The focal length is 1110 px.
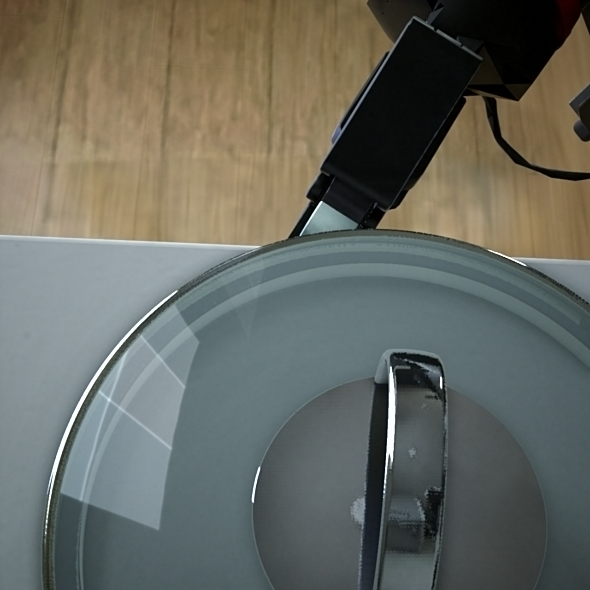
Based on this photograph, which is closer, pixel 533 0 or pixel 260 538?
pixel 260 538

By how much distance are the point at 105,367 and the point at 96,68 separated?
4.112ft

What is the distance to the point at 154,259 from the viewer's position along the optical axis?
0.325 meters

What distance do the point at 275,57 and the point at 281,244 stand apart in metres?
1.238

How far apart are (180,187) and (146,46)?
23.4 centimetres

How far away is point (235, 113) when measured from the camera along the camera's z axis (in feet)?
4.804

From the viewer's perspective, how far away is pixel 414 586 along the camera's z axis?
22.8 centimetres

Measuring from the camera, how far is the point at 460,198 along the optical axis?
1423mm

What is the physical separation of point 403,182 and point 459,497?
12.7cm

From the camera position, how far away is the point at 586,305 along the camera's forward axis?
0.311 m

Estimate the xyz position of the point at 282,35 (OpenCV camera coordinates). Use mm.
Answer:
(-18, -359, 1532)

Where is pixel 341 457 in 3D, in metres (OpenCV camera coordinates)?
(0.011, 0.040, 0.271)

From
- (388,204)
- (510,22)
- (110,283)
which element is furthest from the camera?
(510,22)

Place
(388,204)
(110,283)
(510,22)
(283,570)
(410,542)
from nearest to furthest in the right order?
(410,542)
(283,570)
(110,283)
(388,204)
(510,22)

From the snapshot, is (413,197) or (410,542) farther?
(413,197)

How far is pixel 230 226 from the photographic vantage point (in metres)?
1.382

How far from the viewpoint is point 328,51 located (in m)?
1.523

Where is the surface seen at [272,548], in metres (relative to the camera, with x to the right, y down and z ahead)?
(-0.005, 0.060, 0.261)

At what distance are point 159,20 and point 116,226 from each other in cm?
33.6

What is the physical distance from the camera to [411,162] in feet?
1.182

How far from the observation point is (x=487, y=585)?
10.20 inches

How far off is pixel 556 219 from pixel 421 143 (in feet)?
3.606

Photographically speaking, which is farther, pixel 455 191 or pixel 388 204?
pixel 455 191
